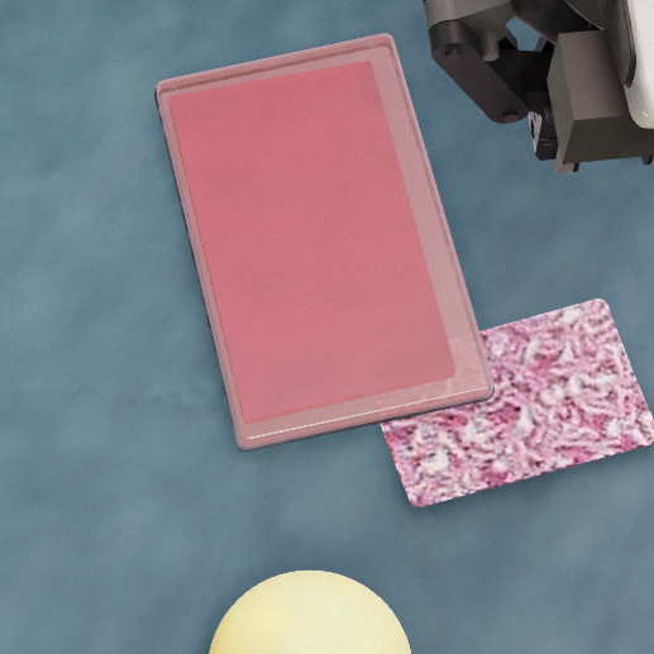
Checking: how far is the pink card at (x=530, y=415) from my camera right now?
Measured from the camera, the pink card at (x=530, y=415) is 0.975 metres away.

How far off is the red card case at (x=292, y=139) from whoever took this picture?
The red card case at (x=292, y=139) has a depth from the camera of 1.004 metres.

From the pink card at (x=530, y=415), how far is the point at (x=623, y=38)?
As the crow flies, the pink card at (x=530, y=415) to the point at (x=623, y=38) is 0.243 metres.

